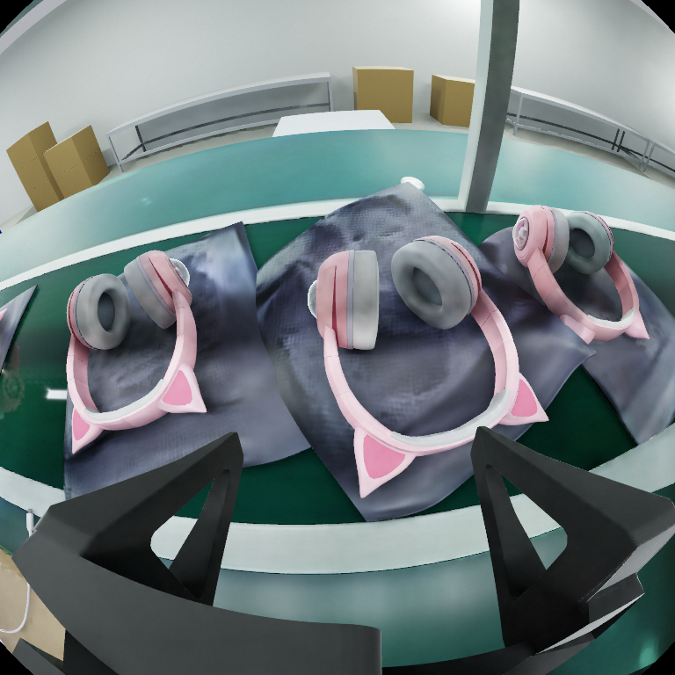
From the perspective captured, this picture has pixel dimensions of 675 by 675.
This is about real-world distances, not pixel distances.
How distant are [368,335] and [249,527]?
18.6cm

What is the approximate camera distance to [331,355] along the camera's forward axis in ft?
0.800

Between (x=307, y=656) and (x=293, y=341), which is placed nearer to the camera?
(x=307, y=656)

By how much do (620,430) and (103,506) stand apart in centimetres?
39.9

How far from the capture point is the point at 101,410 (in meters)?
0.271

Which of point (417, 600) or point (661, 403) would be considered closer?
point (417, 600)

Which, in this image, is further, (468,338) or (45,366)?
(45,366)

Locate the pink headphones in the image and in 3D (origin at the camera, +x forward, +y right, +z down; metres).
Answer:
(340, 310), at (0.244, 0.002, -0.021)

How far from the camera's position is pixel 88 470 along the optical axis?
0.753ft

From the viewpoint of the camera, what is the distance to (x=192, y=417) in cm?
26.6

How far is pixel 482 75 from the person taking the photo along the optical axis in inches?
11.23

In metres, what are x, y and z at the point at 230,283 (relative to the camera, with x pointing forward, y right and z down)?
(0.374, -0.134, -0.068)

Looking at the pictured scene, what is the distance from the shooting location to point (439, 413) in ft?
0.840

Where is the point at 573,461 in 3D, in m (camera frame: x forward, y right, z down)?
(0.219, 0.221, 0.117)

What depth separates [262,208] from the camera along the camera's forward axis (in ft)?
1.631

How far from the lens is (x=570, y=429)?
0.781 ft

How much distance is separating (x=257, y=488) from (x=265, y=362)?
12.1 centimetres

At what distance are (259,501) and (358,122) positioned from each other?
1300mm
